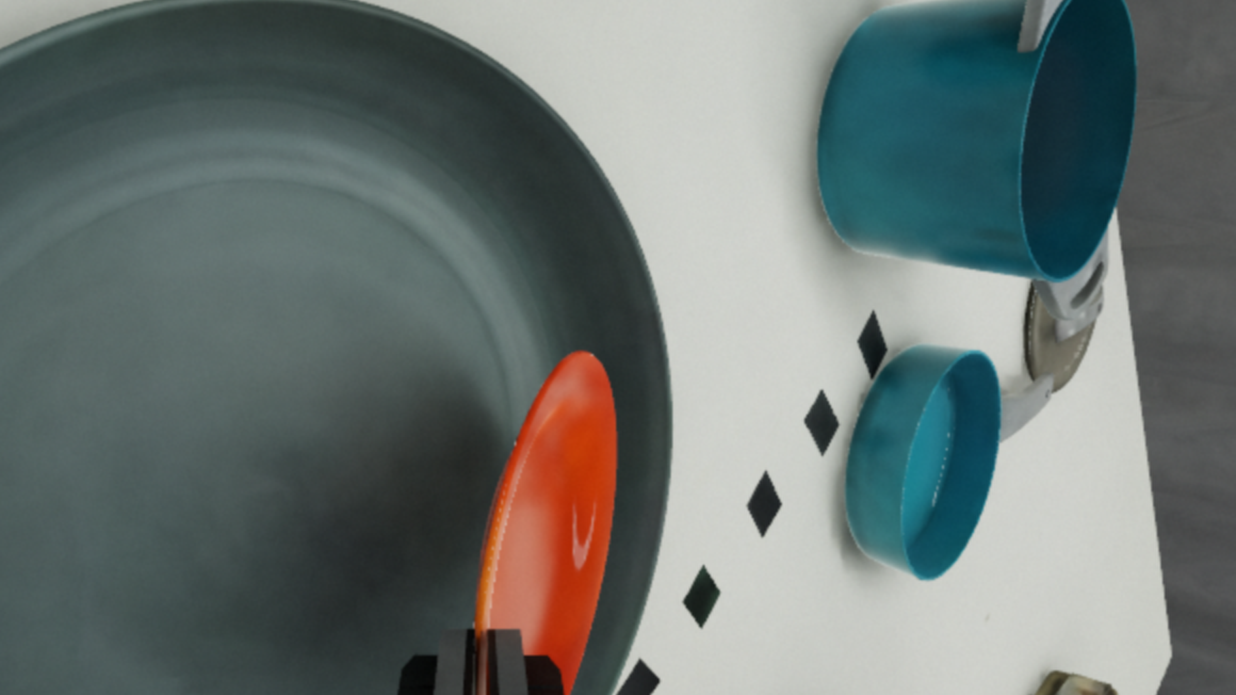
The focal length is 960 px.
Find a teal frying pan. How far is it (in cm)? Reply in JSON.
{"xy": [926, 468], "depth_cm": 50.0}
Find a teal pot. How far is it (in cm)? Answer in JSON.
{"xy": [1020, 106], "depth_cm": 32.7}
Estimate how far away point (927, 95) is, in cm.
35.2
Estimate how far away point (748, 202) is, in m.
0.368
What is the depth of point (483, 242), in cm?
27.6
